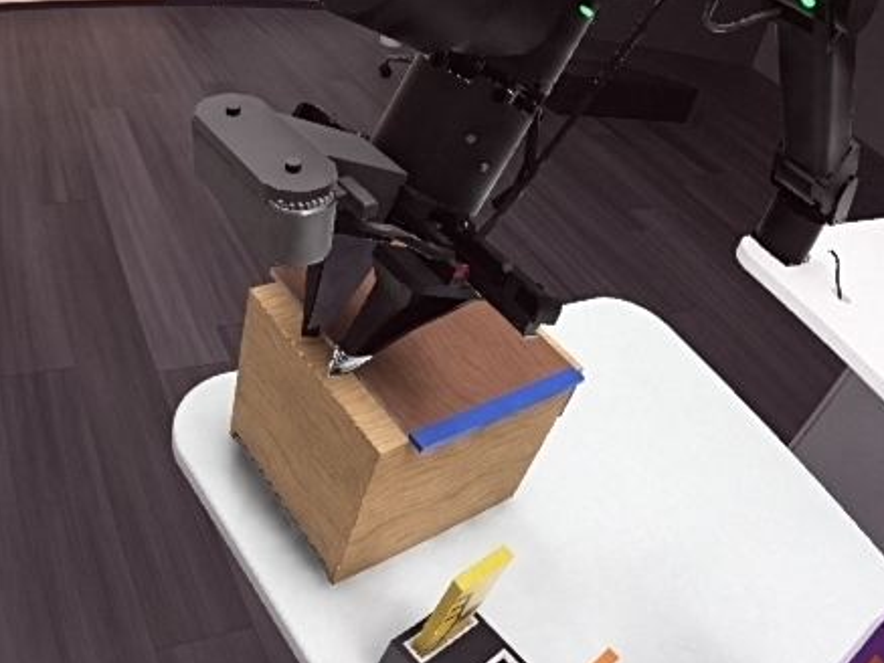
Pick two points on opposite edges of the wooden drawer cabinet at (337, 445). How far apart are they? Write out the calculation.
True span ≈ 17.7 cm
Endpoints: (232, 409), (501, 502)
Span in the image = √((501 − 232)² + (502 − 409)²) = 285 px
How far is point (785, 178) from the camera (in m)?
0.610
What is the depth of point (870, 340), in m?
0.575
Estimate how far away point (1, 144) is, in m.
1.965
